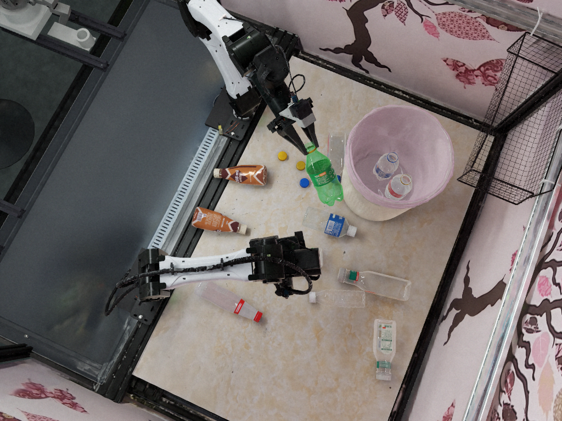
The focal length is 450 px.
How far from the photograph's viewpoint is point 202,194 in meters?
1.380

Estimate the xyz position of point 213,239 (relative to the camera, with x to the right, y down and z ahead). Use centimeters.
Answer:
(-20.2, 8.7, 134.8)

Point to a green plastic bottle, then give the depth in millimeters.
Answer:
(318, 160), 1001 millimeters

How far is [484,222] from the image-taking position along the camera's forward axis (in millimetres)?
1326

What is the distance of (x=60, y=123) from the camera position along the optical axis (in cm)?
143.7

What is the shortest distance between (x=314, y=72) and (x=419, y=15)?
1.291 ft

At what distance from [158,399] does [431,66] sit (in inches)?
49.83

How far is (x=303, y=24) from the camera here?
1434 millimetres

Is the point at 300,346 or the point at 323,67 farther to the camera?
the point at 323,67

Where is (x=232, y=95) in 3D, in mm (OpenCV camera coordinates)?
(-137, -325, 1266)

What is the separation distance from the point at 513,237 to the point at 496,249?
0.075m

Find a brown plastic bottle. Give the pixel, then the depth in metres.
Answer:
[215,222], 1.302 metres

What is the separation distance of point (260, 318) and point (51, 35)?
117.0 centimetres

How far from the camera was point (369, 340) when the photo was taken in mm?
1280

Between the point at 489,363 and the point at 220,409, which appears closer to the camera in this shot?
the point at 489,363

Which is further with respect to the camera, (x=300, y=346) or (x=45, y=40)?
(x=45, y=40)

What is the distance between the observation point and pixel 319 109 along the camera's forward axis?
56.65 inches

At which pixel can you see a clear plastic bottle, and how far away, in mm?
[337, 228], 1291 mm

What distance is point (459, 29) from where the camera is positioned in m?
1.159

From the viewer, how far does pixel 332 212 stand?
136.4cm
